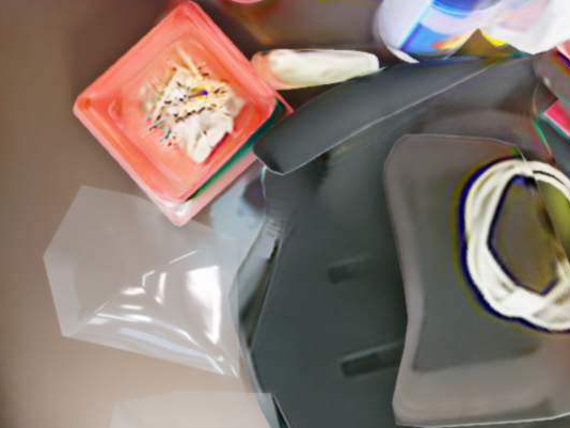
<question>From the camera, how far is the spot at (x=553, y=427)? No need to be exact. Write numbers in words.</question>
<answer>eighty centimetres</answer>
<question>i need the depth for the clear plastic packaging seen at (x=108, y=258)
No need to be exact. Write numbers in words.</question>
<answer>seventy-eight centimetres</answer>
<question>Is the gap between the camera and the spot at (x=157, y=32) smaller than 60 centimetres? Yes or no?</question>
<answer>no</answer>
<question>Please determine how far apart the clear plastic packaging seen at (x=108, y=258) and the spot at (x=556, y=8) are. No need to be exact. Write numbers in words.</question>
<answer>thirty-one centimetres</answer>
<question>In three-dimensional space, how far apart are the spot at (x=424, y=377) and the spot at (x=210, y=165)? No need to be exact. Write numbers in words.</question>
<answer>nineteen centimetres</answer>
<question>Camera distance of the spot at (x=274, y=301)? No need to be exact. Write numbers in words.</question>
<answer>eighty centimetres</answer>
